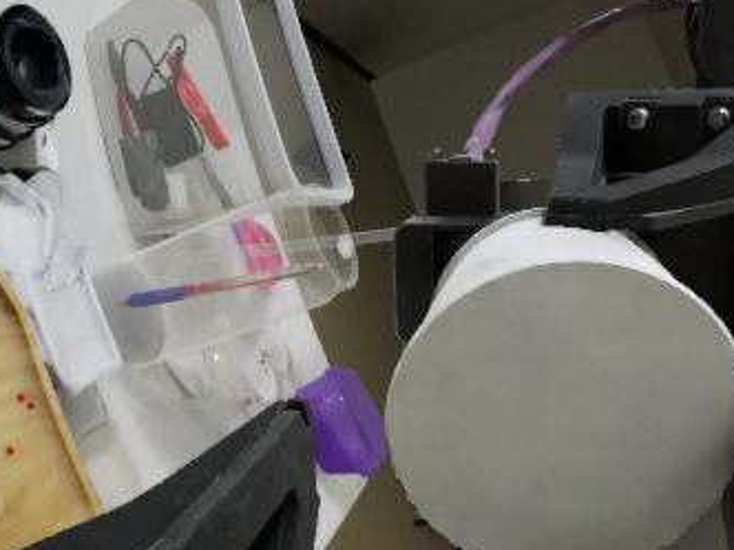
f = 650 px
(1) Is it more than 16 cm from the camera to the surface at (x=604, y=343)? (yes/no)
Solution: No
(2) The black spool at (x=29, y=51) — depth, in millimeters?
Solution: Approx. 369 mm
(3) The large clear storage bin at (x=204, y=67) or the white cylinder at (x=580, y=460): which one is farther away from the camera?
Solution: The large clear storage bin
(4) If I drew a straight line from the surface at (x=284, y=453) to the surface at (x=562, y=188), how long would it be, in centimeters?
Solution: Approx. 6.2 cm
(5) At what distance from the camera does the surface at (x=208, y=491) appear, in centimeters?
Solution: Approx. 7.0 cm
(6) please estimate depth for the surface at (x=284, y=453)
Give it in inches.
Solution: Approx. 3.5 in
